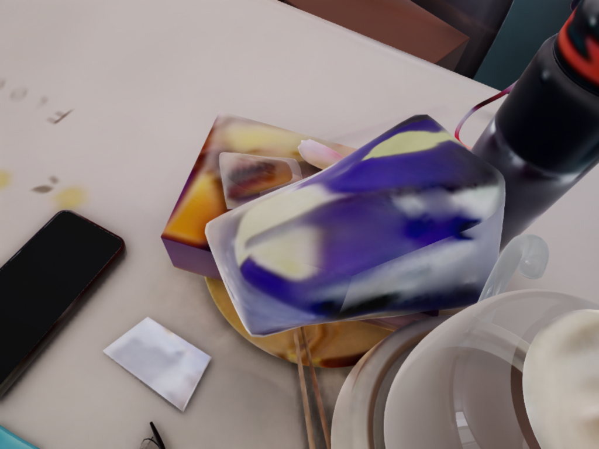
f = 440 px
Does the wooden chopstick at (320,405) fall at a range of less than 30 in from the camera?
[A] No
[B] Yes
B
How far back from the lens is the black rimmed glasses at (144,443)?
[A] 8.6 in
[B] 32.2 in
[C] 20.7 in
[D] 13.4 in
D
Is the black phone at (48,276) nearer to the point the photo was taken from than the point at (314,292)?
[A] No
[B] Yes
A
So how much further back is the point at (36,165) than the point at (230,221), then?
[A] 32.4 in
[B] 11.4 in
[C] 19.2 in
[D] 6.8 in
D
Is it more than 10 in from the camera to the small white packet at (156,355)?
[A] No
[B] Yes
B
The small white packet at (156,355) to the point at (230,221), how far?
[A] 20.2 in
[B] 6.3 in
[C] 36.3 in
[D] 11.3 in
B
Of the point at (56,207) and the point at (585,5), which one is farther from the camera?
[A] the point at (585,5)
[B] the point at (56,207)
B
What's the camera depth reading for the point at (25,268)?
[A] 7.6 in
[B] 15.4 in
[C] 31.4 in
B
